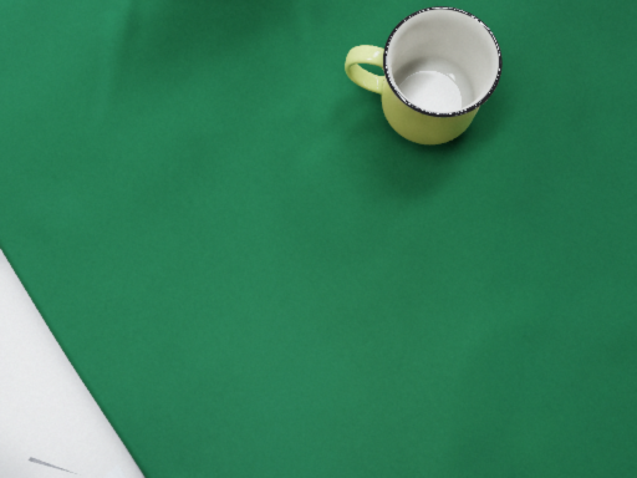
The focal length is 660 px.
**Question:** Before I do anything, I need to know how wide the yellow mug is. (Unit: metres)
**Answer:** 0.111 metres.

